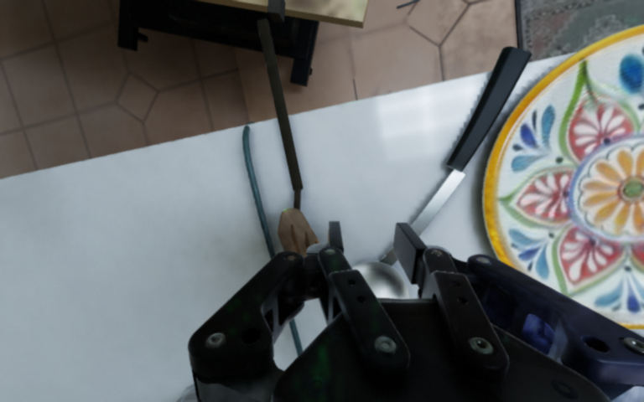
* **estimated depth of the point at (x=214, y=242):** 12 inches
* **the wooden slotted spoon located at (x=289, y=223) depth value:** 10 inches
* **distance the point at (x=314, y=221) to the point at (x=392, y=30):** 45 inches
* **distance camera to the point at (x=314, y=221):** 11 inches
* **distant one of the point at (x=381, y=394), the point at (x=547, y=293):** The point at (x=547, y=293)
